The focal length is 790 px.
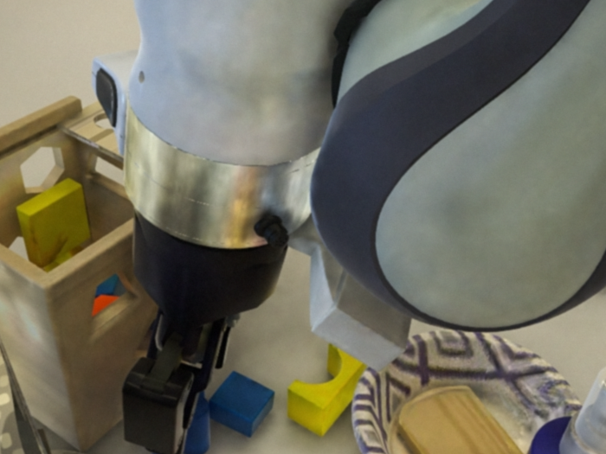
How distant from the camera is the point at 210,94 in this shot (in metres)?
0.293

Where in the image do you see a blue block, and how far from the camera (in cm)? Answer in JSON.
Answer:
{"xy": [227, 404], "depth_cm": 51.1}

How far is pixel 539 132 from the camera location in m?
0.193

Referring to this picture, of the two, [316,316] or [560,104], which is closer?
[560,104]

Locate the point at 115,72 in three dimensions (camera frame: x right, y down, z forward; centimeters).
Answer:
(-8.4, -7.0, 36.7)

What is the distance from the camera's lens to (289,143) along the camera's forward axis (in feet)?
1.020

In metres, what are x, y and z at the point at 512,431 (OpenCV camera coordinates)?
(0.141, 0.138, 0.523)

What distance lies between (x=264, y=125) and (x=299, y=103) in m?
0.016

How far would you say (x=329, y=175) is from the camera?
22.5 centimetres

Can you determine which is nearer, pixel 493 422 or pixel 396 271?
pixel 396 271

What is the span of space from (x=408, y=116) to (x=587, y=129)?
0.148 ft

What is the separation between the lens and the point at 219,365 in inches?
20.02

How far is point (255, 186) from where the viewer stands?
1.045 feet

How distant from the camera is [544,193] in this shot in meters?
0.199

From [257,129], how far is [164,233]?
0.078 metres

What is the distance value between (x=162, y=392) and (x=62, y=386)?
120 mm

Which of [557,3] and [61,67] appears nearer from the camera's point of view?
[557,3]

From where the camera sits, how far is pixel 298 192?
335 millimetres

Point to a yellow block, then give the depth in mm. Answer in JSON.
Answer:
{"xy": [58, 212], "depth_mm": 550}
